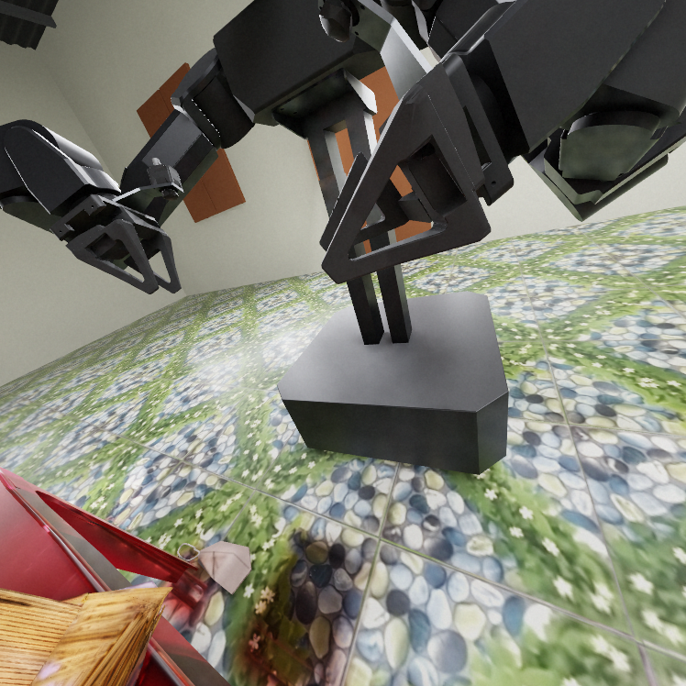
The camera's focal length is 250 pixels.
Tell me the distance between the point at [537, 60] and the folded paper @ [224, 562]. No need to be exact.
35 inches
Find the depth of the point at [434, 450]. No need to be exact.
24 inches
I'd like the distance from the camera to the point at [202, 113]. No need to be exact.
19 inches
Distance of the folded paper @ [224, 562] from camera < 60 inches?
yes
